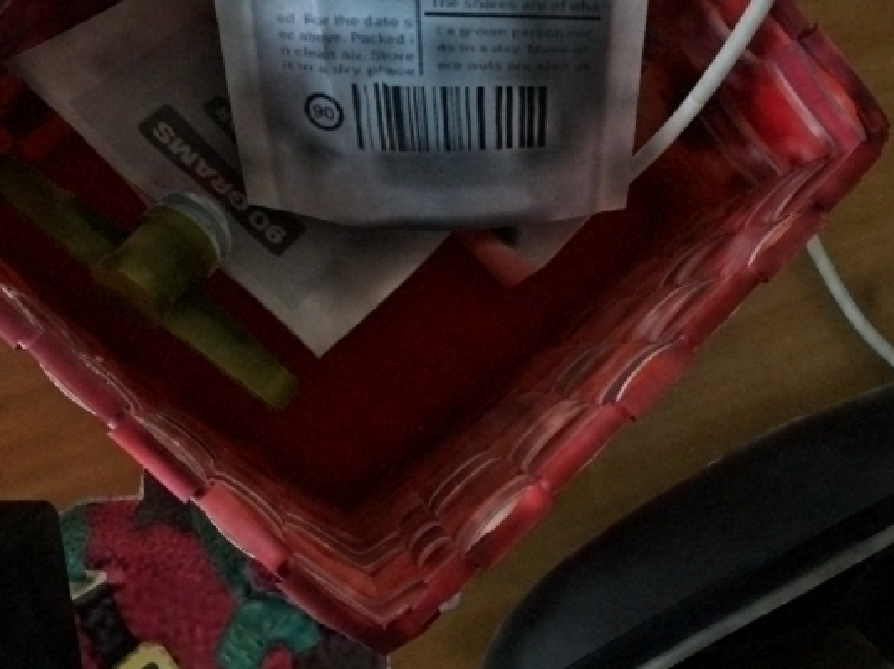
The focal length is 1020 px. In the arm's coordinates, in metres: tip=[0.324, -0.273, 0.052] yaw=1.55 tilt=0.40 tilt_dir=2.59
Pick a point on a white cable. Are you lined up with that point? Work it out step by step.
White cable: at (755, 14)
Spot straight below the gripper: (418, 472)
Offset right in the image ≈ 0.051 m
Offset up in the image ≈ 0.082 m
Image right, in the arm's axes = (cos(yaw), sin(yaw)) = (cos(1.55), sin(1.55)) = (0.021, 1.000)
Image up, in the arm's axes = (-sin(yaw), cos(yaw)) = (-1.000, 0.021)
Move = offset right × image right + offset up × image up = 0.051 × (0.021, 1.000) + 0.082 × (-1.000, 0.021) = (-0.081, 0.053) m
New position = tip + move = (0.324, -0.273) + (-0.081, 0.053) = (0.243, -0.220) m
Distance to move = √((-0.081)² + 0.053²) = 0.097 m
Lined up (within 0.02 m)? 0.097 ≥ 0.02, so no
